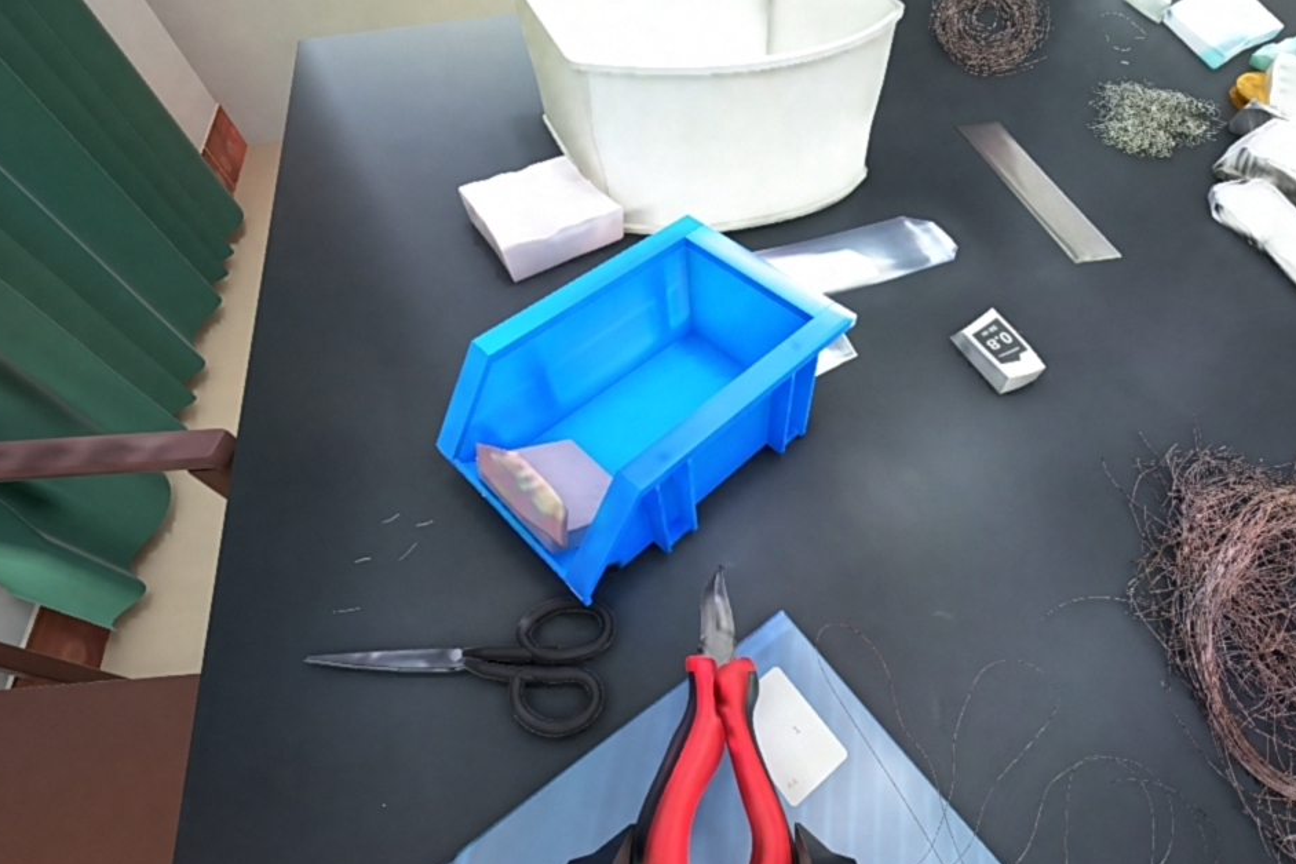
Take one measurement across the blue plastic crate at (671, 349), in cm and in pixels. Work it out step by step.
Physical span ≈ 13.3 cm
Edge pixels: (563, 286), (729, 475)
Apparent span = √((729 - 563)² + (475 - 286)²) = 252 px
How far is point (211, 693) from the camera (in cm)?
26.7
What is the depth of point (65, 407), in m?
1.009
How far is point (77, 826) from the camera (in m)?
0.638
